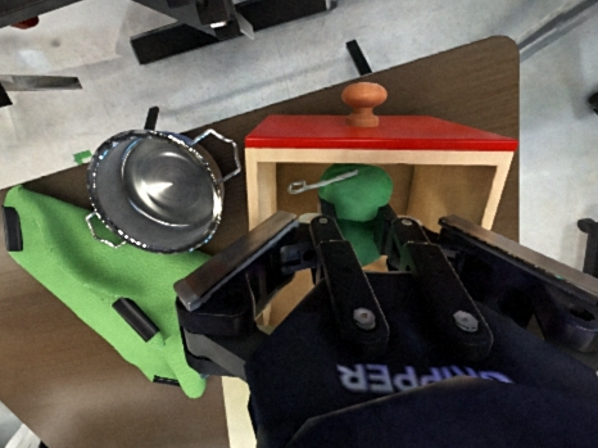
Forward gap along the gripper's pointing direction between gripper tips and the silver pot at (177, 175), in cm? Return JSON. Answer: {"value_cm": 5.2}
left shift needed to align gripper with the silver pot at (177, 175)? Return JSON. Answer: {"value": true}
